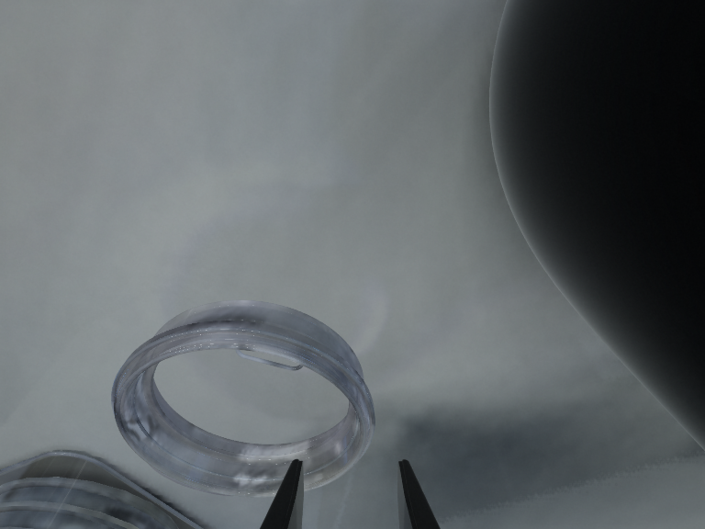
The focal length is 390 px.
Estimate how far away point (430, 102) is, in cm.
8.6
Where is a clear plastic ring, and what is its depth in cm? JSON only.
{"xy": [176, 410], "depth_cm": 12.5}
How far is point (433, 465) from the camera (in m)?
0.164
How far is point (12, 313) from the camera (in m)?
0.119
